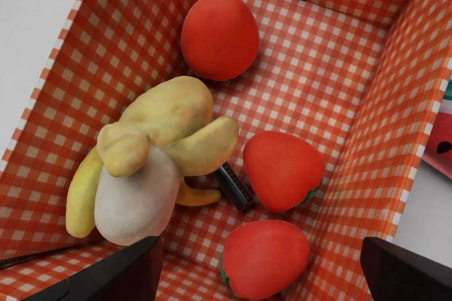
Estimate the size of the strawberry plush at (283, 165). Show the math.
Physical size ≈ 5.1 cm
Opposite edges: (266, 130), (303, 204)
Size in pixels = √((303 − 266)² + (204 − 130)²) = 83 px
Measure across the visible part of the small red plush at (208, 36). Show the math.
Physical size ≈ 5.1 cm
Opposite edges: (181, 36), (259, 36)
Size in pixels = 259 − 181 = 78 px
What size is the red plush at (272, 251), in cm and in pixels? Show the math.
Physical size ≈ 5.6 cm
Opposite edges: (222, 277), (305, 235)
Size in pixels = √((305 − 222)² + (277 − 235)²) = 93 px
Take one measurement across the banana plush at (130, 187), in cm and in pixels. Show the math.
Physical size ≈ 9.3 cm
Opposite edges: (72, 235), (210, 123)
Size in pixels = √((210 − 72)² + (235 − 123)²) = 178 px
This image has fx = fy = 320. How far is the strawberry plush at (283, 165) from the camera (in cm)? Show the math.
Depth = focal length × physical size ÷ size in pixels = 320 × 5.1 ÷ 83 = 19.7 cm
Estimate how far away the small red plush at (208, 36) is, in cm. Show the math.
Depth = focal length × physical size ÷ size in pixels = 320 × 5.1 ÷ 78 = 20.9 cm
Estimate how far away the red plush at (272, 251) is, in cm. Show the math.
Depth = focal length × physical size ÷ size in pixels = 320 × 5.6 ÷ 93 = 19.3 cm
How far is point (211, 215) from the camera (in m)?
0.233
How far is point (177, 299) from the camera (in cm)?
18.4
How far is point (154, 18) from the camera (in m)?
0.198
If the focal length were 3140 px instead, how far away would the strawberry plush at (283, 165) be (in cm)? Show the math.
Depth = focal length × physical size ÷ size in pixels = 3140 × 5.1 ÷ 83 = 192.9 cm
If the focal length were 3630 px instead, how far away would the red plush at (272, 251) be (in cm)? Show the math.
Depth = focal length × physical size ÷ size in pixels = 3630 × 5.6 ÷ 93 = 218.6 cm
